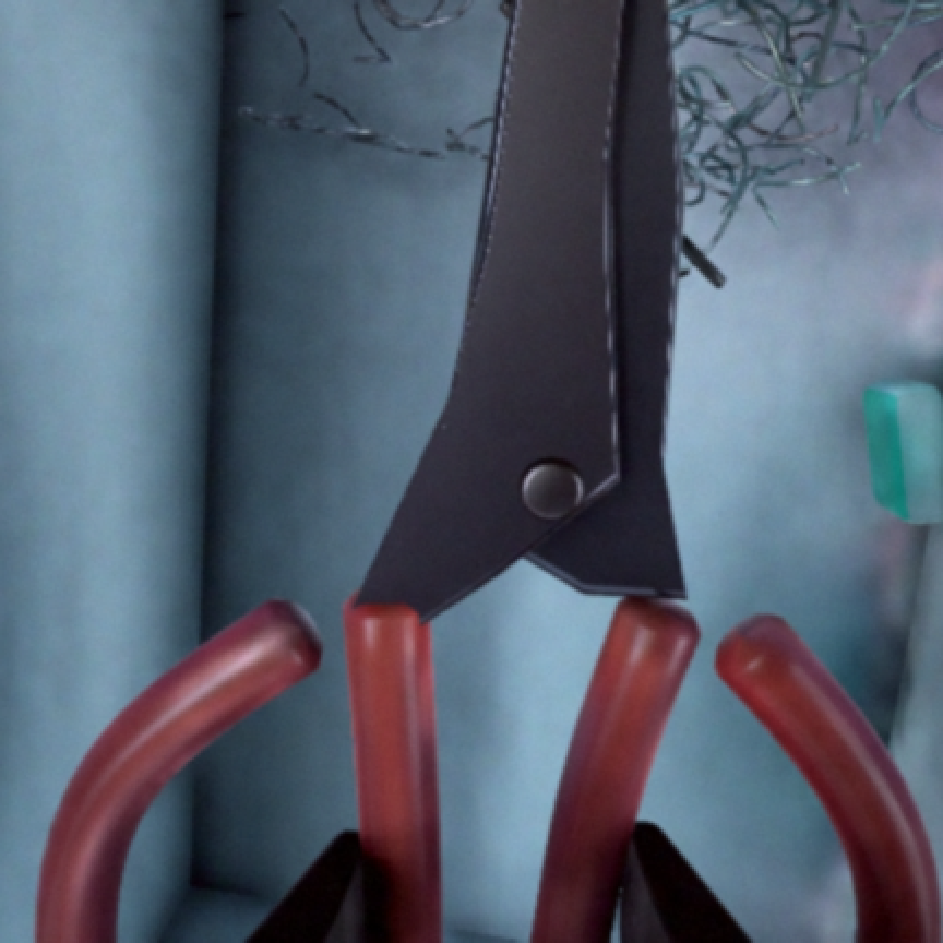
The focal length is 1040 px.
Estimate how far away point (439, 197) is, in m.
0.22
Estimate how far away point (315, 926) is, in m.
0.09
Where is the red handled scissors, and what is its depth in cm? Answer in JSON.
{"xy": [483, 494], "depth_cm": 9.3}
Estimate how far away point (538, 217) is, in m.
0.09
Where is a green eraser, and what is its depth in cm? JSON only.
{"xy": [909, 422], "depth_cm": 18.6}
